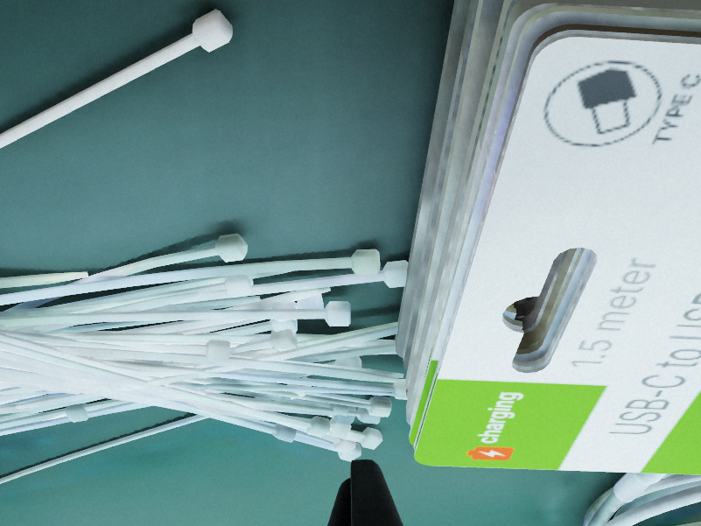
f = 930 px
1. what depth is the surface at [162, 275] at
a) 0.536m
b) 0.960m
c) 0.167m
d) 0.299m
c) 0.167m
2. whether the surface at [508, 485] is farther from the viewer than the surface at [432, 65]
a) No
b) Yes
b) Yes
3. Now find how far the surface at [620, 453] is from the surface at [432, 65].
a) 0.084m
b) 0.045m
a) 0.084m
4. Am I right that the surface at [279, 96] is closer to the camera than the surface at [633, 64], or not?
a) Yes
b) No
b) No
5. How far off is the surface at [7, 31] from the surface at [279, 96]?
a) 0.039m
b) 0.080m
a) 0.039m
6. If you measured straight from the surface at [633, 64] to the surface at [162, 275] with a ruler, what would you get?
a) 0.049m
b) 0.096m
b) 0.096m
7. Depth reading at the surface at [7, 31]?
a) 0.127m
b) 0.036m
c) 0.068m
a) 0.127m
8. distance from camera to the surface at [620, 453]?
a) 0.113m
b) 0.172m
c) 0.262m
b) 0.172m
